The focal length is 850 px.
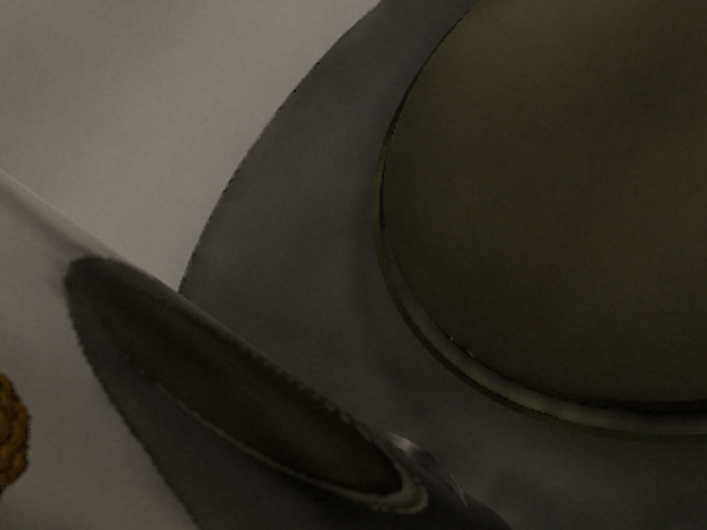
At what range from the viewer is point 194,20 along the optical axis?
293mm

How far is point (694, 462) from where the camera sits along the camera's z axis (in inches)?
4.85

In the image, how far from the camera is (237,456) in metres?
0.076

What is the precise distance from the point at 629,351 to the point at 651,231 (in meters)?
0.020

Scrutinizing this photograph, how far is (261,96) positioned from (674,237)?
14.2 cm

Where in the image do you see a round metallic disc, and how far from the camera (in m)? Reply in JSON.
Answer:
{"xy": [565, 223], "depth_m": 0.143}

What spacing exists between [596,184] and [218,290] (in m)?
0.093

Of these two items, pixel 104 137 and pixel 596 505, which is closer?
pixel 596 505

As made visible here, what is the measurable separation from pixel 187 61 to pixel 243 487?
0.225m

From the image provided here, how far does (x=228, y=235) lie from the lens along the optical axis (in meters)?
0.207

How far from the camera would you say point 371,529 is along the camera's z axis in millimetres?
91

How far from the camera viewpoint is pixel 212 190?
0.228m

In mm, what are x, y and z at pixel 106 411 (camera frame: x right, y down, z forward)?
(-18, 11, 65)

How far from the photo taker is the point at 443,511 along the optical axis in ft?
0.351

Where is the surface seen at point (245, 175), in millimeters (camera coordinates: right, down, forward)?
(-28, -23, 216)

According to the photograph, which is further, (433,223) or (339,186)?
(339,186)

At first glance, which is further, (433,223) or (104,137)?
(104,137)

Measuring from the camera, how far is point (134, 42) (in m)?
0.310
